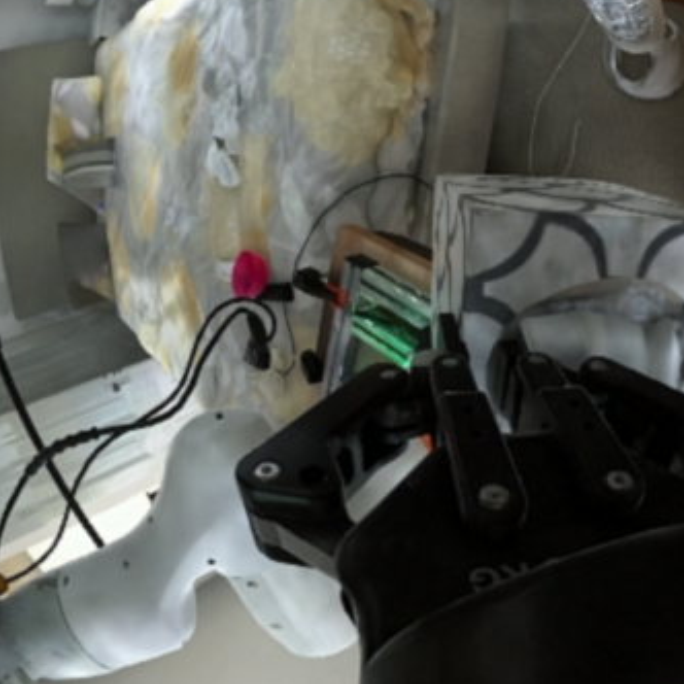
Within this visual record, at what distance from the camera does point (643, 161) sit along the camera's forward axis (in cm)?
88.1

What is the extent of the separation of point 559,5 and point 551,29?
8.5cm

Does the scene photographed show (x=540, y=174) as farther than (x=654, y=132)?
Yes

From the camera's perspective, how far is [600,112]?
91.2 cm

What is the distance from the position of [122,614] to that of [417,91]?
97.8 cm

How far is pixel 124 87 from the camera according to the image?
142.2 centimetres

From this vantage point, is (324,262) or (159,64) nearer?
(324,262)

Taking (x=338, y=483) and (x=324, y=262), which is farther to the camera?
(x=324, y=262)

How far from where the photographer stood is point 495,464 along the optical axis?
0.255 ft

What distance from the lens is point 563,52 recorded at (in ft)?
2.97

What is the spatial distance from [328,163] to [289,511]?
801mm

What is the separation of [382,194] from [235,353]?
0.64 metres

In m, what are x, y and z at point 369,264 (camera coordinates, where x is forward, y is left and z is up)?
(0.652, -0.042, 0.117)

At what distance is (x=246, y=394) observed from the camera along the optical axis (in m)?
1.30

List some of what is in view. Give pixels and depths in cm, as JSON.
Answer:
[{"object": "pink bowl", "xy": [256, 270], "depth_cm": 99.8}]

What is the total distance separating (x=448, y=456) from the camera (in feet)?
0.30

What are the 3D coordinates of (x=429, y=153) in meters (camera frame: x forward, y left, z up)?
(0.904, -0.194, 0.427)

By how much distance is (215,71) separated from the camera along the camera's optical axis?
0.92 m
